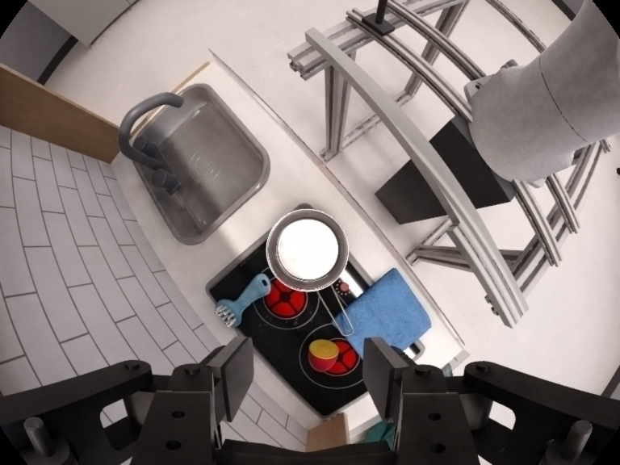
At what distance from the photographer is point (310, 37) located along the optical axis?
283 mm

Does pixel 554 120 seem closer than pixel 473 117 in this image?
Yes

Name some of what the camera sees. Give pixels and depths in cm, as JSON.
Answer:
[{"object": "blue brush", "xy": [228, 312], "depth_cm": 31.6}, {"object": "silver pot", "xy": [305, 240], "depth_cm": 32.7}]

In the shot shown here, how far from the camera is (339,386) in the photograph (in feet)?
1.052

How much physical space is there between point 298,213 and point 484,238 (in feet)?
0.777

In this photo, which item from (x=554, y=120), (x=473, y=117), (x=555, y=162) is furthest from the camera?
(x=473, y=117)

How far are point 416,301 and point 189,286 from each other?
329 mm

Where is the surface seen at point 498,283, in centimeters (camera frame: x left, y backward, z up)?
(-24.2, -25.6, -6.6)

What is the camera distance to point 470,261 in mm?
270

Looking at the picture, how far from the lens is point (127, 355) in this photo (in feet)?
0.597

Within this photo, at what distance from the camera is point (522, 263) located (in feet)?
0.980

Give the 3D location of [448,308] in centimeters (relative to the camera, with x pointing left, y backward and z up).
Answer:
(-52.3, -82.3, -28.8)

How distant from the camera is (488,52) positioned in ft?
2.724

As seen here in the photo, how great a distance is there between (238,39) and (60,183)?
1.096 metres

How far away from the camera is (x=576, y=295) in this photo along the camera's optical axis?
765 millimetres

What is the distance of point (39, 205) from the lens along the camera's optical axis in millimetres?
165

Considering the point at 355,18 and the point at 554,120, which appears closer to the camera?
the point at 554,120

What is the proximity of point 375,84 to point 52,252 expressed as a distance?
42.0 centimetres
